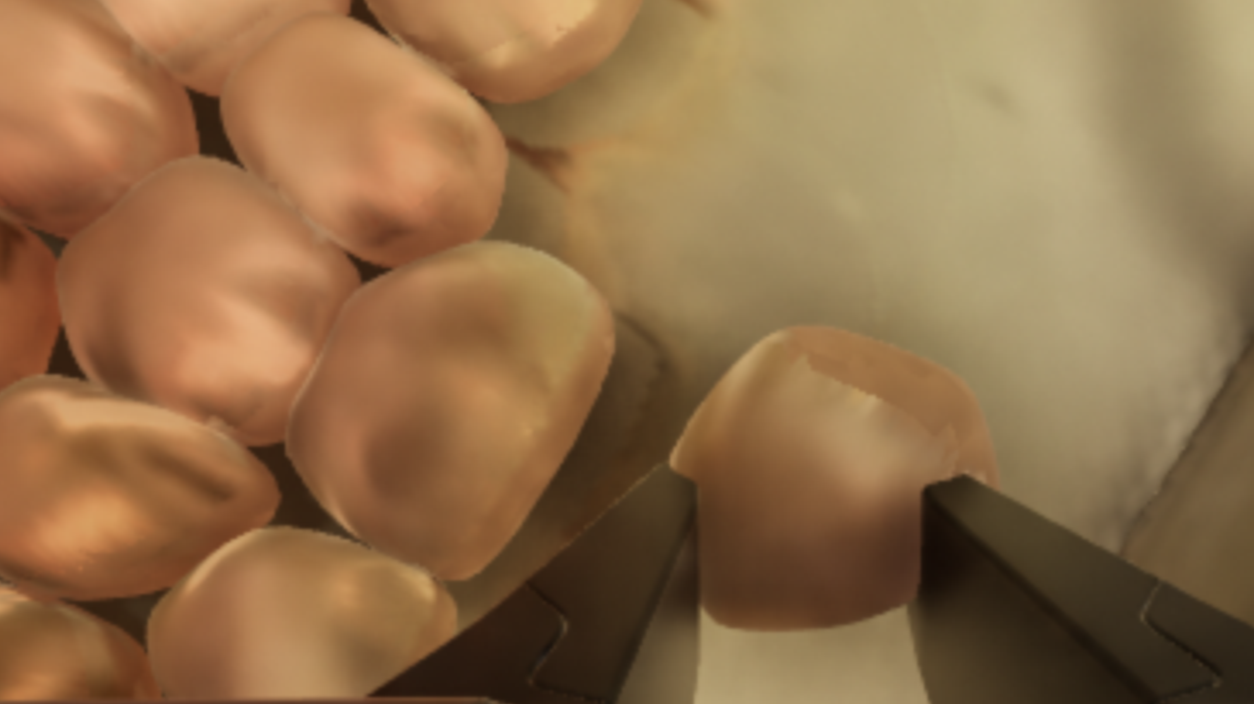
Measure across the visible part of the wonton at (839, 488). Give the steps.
True size ≈ 3.0 cm
Edge pixels: (803, 326), (868, 618)
Size in the image = sqrt((868 - 803)^2 + (618 - 326)^2) = 299 px
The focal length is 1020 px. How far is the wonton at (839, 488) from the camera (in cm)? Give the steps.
Depth = focal length * true size / size in the image = 1020 * 3.0 / 299 = 10.2 cm
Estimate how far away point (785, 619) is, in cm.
10.1
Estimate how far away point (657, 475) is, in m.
0.102
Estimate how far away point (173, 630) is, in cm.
10.6
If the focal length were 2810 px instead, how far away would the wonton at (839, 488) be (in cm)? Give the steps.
Depth = focal length * true size / size in the image = 2810 * 3.0 / 299 = 28.2 cm
